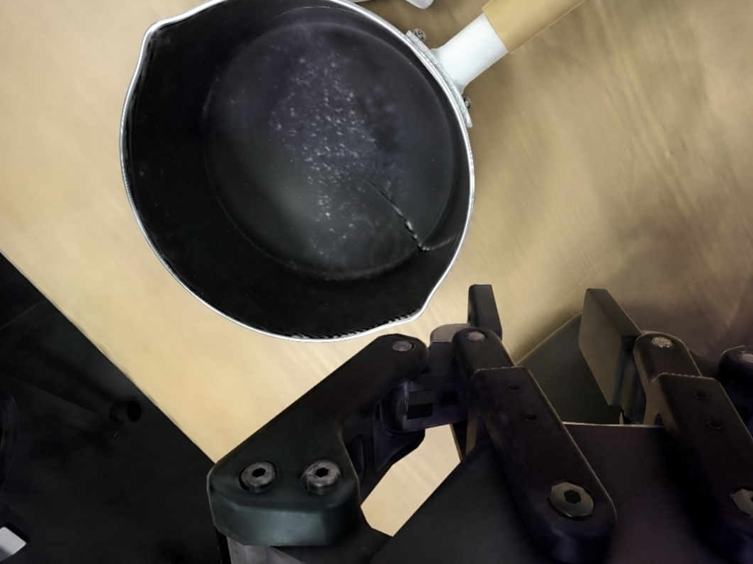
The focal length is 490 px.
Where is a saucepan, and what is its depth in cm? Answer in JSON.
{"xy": [280, 159], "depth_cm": 29.8}
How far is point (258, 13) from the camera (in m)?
0.24
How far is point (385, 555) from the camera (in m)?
0.07
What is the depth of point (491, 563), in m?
0.07
